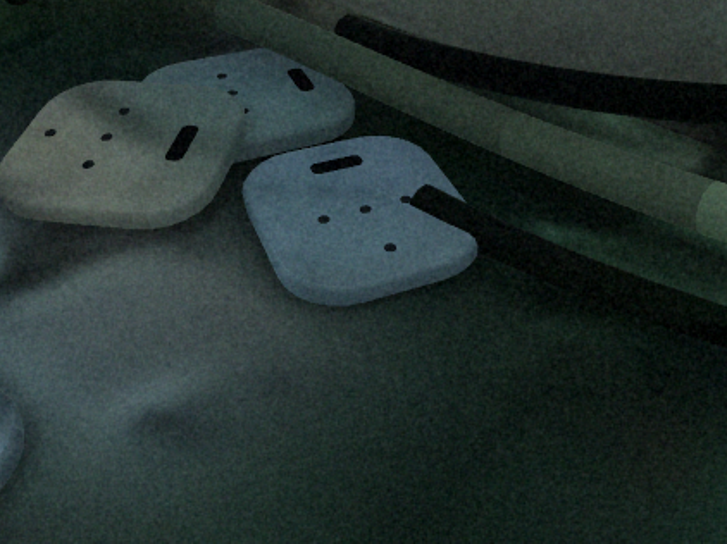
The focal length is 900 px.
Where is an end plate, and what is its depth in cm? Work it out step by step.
Pixel: (167, 171)
Endpoints: (12, 147), (233, 161)
Span in the image = √((233 − 12)² + (161 − 147)²) = 221 px
Real span ≈ 3.7 cm
Depth = focal length × real span / span in the image = 900 × 3.7 / 221 = 15.1 cm
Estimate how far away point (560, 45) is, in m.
0.174
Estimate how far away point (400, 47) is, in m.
0.163
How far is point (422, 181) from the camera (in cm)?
14.6
